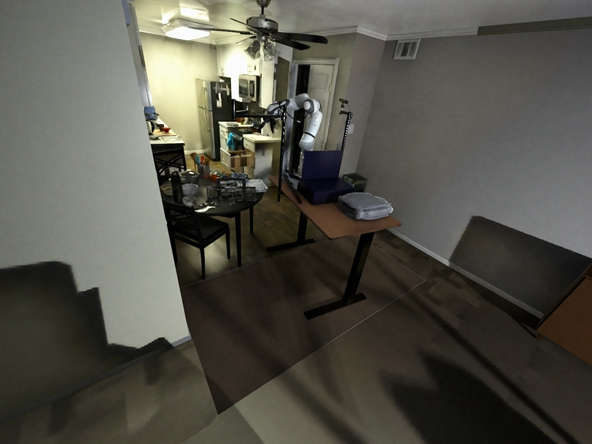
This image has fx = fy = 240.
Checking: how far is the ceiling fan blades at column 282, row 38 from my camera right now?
2.20 meters.

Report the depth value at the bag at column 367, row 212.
1.81 meters.

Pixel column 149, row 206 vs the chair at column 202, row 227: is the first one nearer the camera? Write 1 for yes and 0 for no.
1

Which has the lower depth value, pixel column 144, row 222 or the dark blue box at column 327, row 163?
Pixel column 144, row 222.

